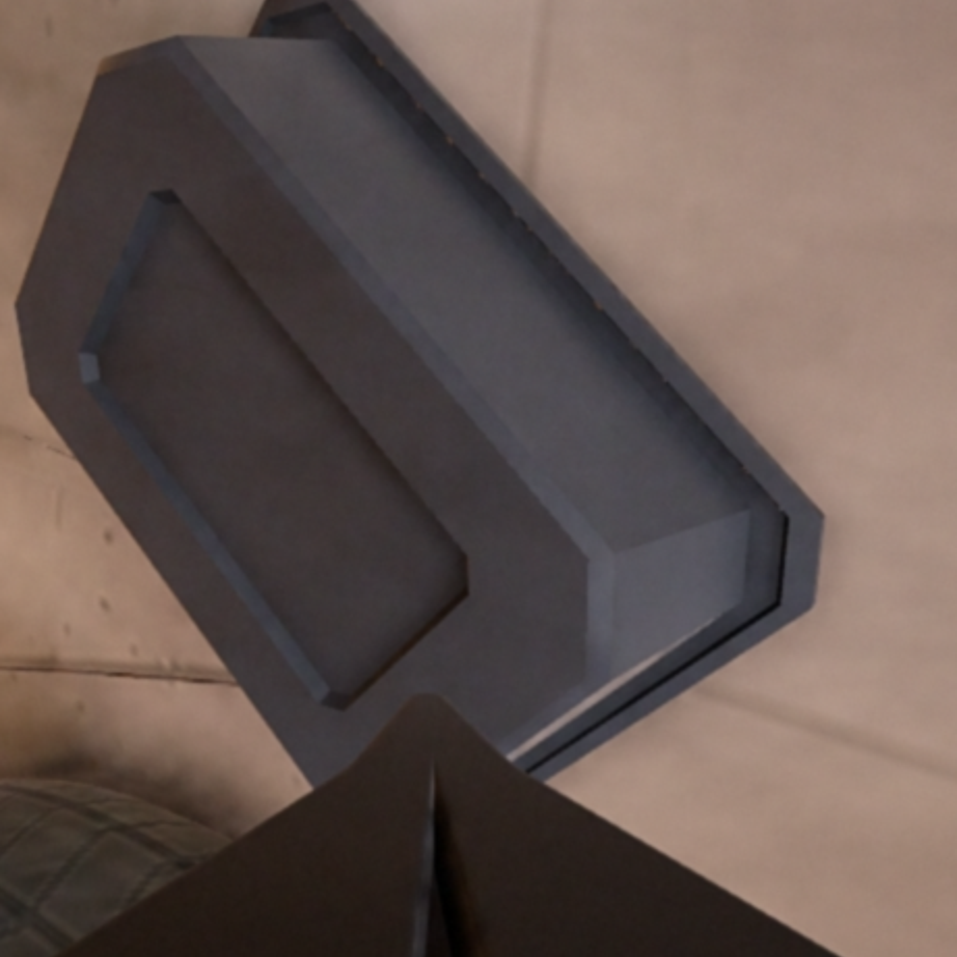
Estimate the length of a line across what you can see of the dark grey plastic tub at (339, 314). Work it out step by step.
True span ≈ 17.8 cm
Opposite edges: (134, 48), (624, 729)
Span in pixels = √((624 - 134)² + (729 - 48)²) = 839 px
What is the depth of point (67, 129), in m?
0.261
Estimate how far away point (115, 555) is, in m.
0.312
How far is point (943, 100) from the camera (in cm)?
13.8
